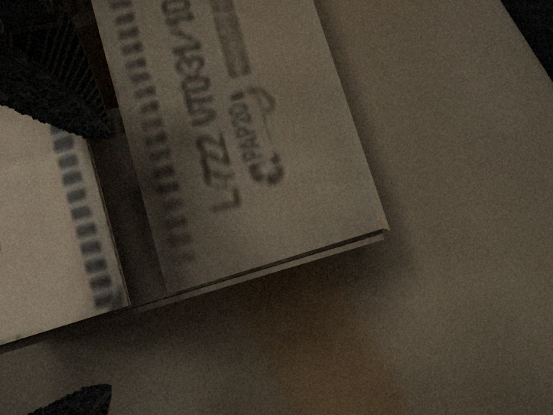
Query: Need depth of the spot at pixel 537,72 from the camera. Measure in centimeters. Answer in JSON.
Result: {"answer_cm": 27.7}
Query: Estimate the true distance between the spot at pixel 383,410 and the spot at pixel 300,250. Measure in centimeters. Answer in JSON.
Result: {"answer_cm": 12.8}
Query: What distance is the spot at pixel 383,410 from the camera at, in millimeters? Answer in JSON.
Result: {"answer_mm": 257}
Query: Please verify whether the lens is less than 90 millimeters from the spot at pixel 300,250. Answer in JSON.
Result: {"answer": false}
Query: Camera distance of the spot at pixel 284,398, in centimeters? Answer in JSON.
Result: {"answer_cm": 26.0}
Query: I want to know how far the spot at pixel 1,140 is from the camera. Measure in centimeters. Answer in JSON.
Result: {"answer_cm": 18.9}
